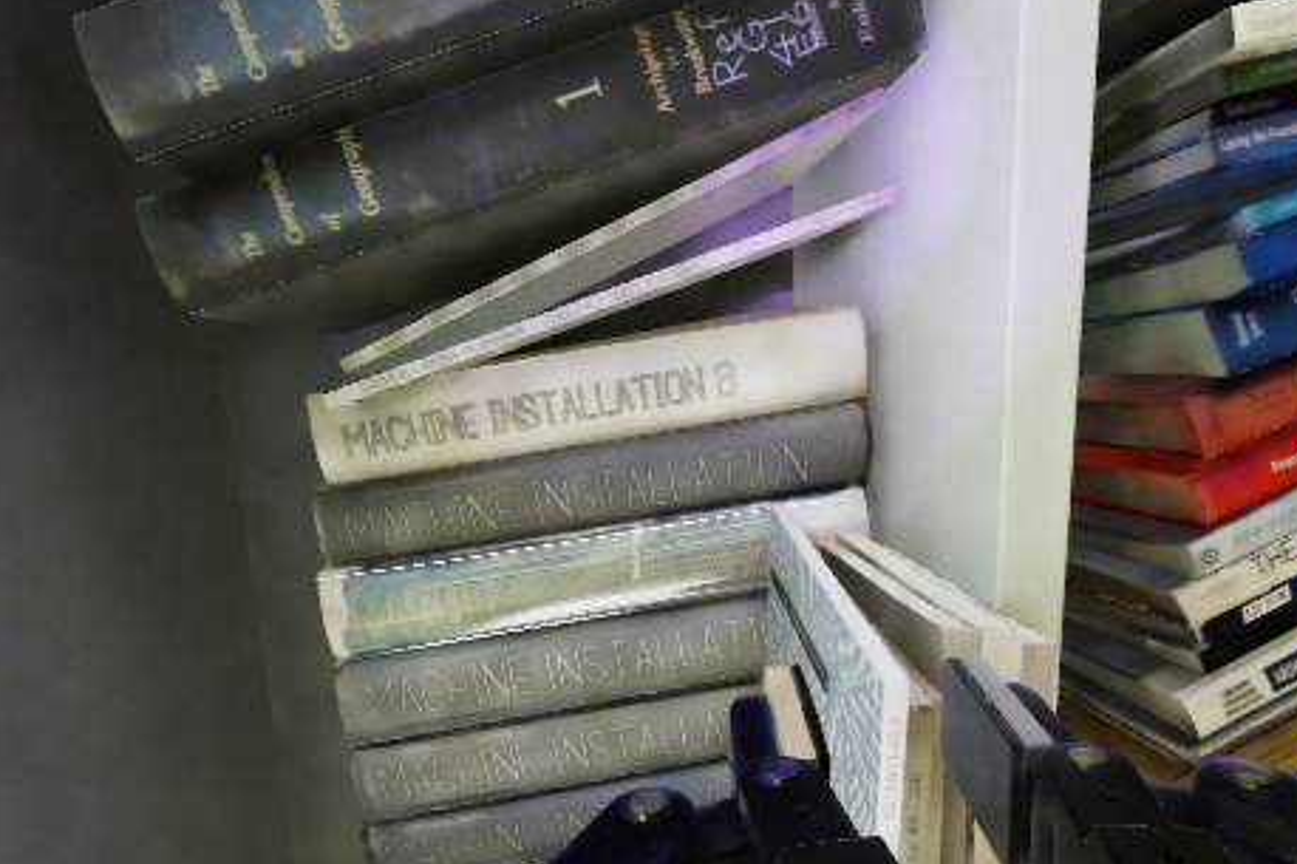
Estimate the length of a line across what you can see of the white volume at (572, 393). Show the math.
Actual size: about 25.3 cm
Endpoints: (311, 438), (866, 343)
Size in pixels = sqrt((866 - 311)^2 + (438 - 343)^2) = 563 px
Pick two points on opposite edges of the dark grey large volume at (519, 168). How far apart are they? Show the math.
Actual size: about 28.3 cm
Endpoints: (170, 293), (925, 24)
Size in pixels = sqrt((925 - 170)^2 + (293 - 24)^2) = 801 px
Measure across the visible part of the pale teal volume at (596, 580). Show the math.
Actual size: about 4.1 cm
Endpoints: (589, 530), (602, 616)
Size in pixels = sqrt((602 - 589)^2 + (616 - 530)^2) = 87 px
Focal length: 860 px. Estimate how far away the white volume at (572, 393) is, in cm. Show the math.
Distance from the camera = focal length * actual size / size in pixels = 860 * 25.3 / 563 = 38.6 cm
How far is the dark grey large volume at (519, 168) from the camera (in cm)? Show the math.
Distance from the camera = focal length * actual size / size in pixels = 860 * 28.3 / 801 = 30.4 cm
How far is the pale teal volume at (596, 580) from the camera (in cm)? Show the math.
Distance from the camera = focal length * actual size / size in pixels = 860 * 4.1 / 87 = 40.5 cm
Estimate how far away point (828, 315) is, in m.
0.391
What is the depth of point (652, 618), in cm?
40.9
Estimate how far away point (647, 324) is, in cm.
54.5
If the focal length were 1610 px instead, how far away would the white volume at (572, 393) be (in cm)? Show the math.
Distance from the camera = focal length * actual size / size in pixels = 1610 * 25.3 / 563 = 72.3 cm
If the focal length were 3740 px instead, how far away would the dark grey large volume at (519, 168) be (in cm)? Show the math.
Distance from the camera = focal length * actual size / size in pixels = 3740 * 28.3 / 801 = 132.1 cm
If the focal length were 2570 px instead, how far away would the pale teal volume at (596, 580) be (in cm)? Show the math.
Distance from the camera = focal length * actual size / size in pixels = 2570 * 4.1 / 87 = 121.1 cm
